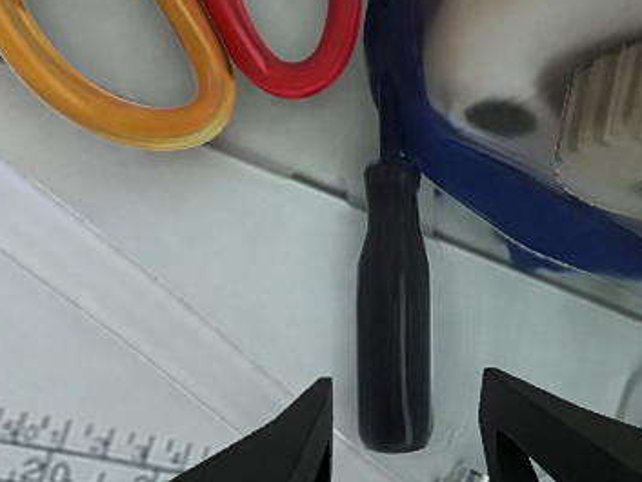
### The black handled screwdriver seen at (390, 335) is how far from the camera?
The distance between the camera and the black handled screwdriver seen at (390, 335) comes out to 5.6 inches.

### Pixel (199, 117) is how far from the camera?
The distance between the camera and pixel (199, 117) comes out to 5.5 inches.

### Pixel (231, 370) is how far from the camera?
The distance between the camera and pixel (231, 370) comes out to 5.6 inches.

